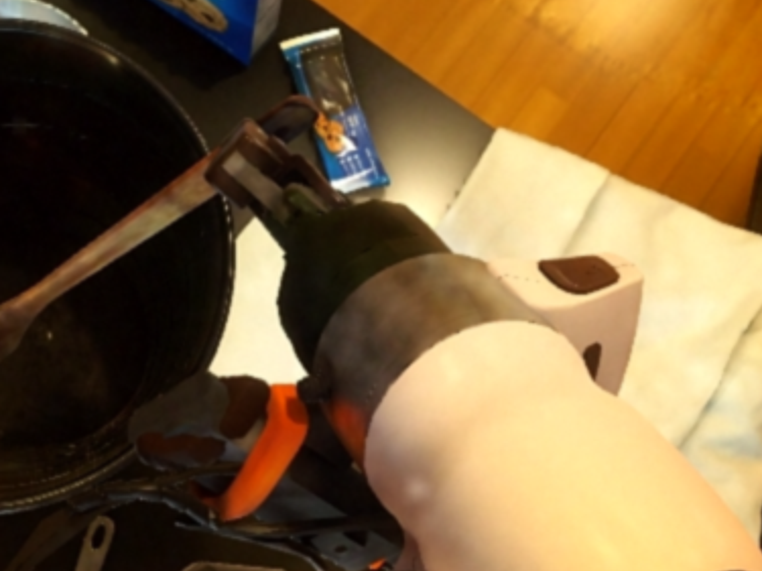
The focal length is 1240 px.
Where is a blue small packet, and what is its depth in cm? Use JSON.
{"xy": [348, 120], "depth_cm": 98.2}
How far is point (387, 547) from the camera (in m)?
0.525
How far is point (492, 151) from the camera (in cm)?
95.7
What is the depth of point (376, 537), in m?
0.519
